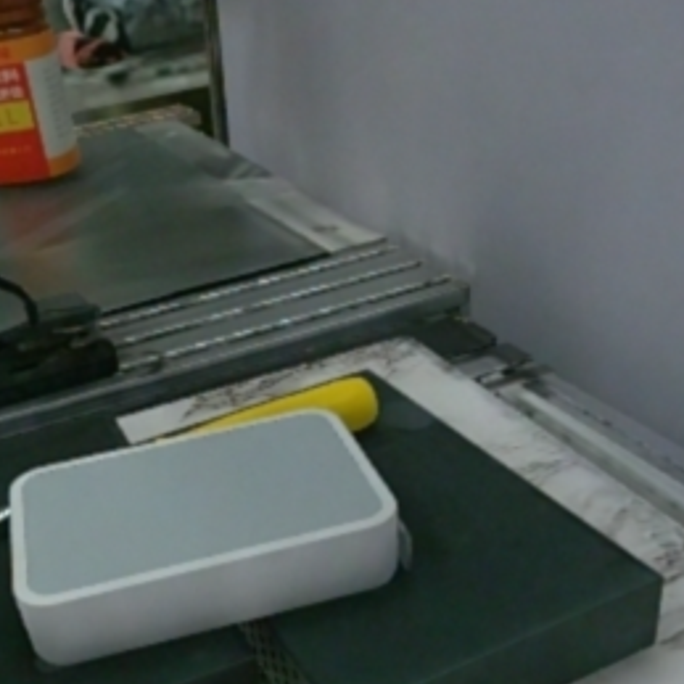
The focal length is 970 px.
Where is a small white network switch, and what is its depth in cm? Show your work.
Pixel: (268, 550)
Edges: (13, 576), (385, 483)
Apparent size = √((385 - 13)² + (576 - 483)²) = 383 px
Actual size ≈ 10.4 cm
Depth = focal length × actual size / apparent size = 970 × 10.4 / 383 = 26.3 cm
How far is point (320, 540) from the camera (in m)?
0.253
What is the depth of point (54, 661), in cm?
25.5
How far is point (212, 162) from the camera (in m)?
0.783
